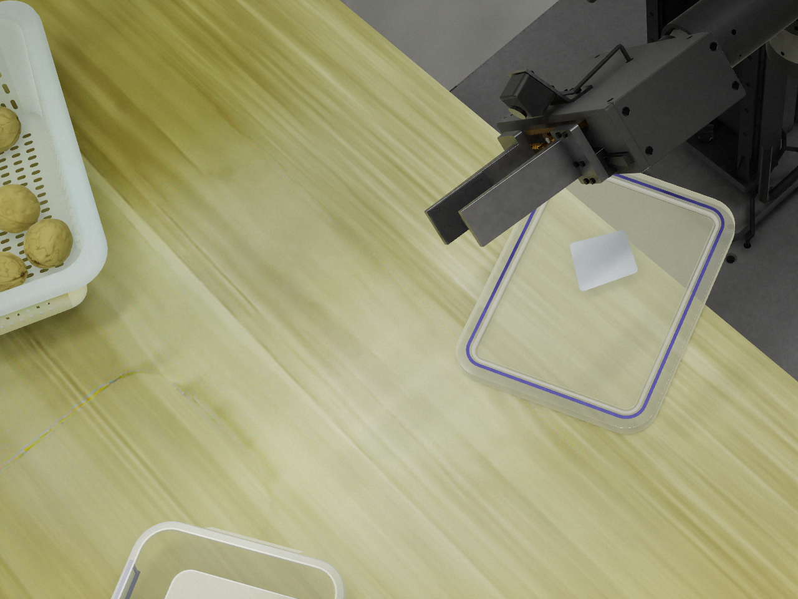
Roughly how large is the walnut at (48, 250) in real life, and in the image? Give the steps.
Actual size ~ 3.8 cm
Edge pixels: (48, 218), (48, 268)
Size in the image = 268 - 218 = 50 px
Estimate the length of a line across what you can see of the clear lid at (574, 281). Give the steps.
Actual size ~ 14.9 cm
Edge pixels: (502, 250), (692, 332)
Size in the image = sqrt((692 - 502)**2 + (332 - 250)**2) = 207 px
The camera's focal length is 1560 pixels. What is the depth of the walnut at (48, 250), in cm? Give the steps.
Distance = focal length * actual size / size in the image = 1560 * 3.8 / 50 = 118.6 cm
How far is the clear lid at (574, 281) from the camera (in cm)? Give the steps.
Distance = focal length * actual size / size in the image = 1560 * 14.9 / 207 = 112.3 cm
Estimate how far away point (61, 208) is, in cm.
121.7
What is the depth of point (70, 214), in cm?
115.3
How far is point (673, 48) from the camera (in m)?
0.92
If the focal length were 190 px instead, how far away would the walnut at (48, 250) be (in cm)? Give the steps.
Distance = focal length * actual size / size in the image = 190 * 3.8 / 50 = 14.4 cm
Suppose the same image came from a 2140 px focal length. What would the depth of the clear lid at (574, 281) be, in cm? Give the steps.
Distance = focal length * actual size / size in the image = 2140 * 14.9 / 207 = 154.0 cm
